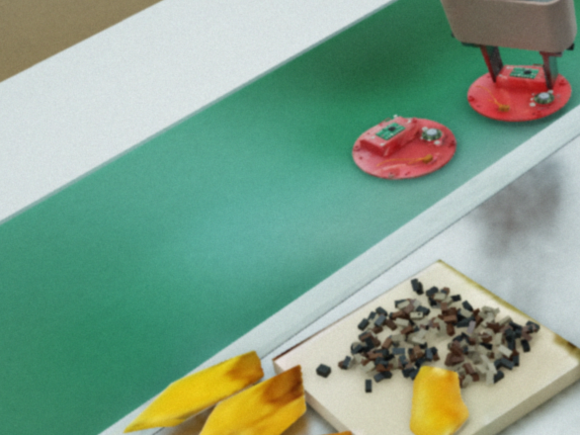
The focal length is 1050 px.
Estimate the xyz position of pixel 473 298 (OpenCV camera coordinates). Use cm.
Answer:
(18.3, 8.0, 104.8)

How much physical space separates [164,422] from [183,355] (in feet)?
0.386

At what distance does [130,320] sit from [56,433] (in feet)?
0.532

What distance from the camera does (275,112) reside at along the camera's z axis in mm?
1420

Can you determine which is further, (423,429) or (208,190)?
(208,190)

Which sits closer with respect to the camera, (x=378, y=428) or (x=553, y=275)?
(x=378, y=428)

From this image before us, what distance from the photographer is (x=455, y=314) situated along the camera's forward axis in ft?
3.368

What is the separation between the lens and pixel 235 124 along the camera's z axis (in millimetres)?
1413

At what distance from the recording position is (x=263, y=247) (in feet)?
3.932

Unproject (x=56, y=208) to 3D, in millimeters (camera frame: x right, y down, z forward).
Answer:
(-297, -12, 1324)

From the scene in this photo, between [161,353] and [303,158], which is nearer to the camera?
[161,353]

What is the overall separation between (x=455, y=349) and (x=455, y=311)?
0.061 m

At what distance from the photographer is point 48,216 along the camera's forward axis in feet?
4.309

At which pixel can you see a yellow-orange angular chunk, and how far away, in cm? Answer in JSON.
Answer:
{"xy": [243, 413], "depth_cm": 96.4}

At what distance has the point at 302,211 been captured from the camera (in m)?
1.240

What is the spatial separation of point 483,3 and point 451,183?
0.207 m

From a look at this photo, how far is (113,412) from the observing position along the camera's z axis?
1032mm

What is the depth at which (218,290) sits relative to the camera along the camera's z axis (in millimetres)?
1152
